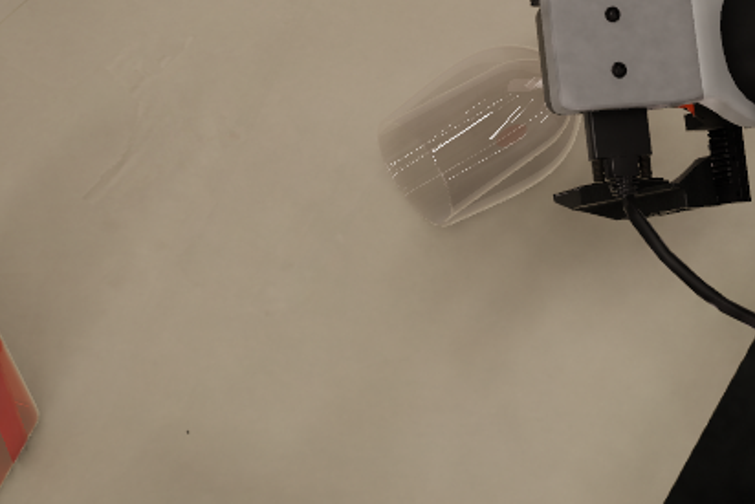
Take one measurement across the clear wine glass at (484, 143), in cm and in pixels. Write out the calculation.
Actual size ≈ 6.6 cm
Edges: (438, 73), (517, 194)
Size in pixels = √((517 - 438)² + (194 - 73)²) = 145 px
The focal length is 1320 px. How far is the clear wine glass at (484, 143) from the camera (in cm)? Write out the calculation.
Distance from the camera = focal length · actual size / size in pixels = 1320 · 6.6 / 145 = 60.1 cm
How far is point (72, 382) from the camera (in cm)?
56.2
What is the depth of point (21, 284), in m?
0.583
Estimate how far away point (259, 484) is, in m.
0.549
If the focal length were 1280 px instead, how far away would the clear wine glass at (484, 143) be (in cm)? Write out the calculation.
Distance from the camera = focal length · actual size / size in pixels = 1280 · 6.6 / 145 = 58.3 cm
